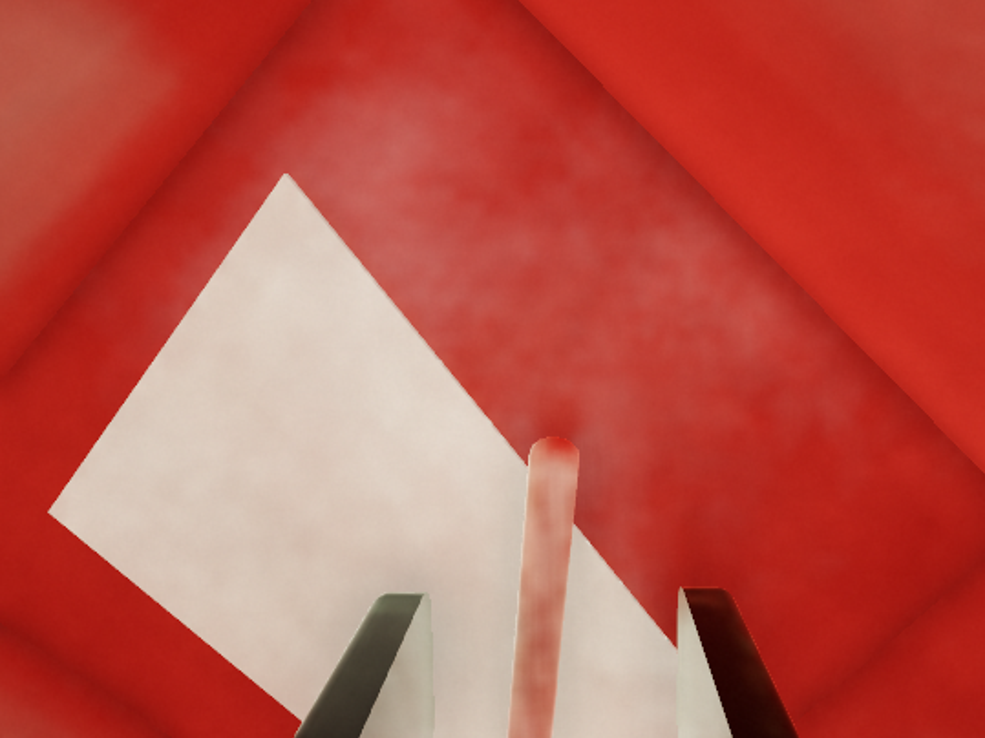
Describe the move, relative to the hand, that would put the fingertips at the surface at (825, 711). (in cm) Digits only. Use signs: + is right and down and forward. [3.7, 1.2, 0.6]
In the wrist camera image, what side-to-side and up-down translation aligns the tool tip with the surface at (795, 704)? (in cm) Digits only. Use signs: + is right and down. [3.4, 1.2]
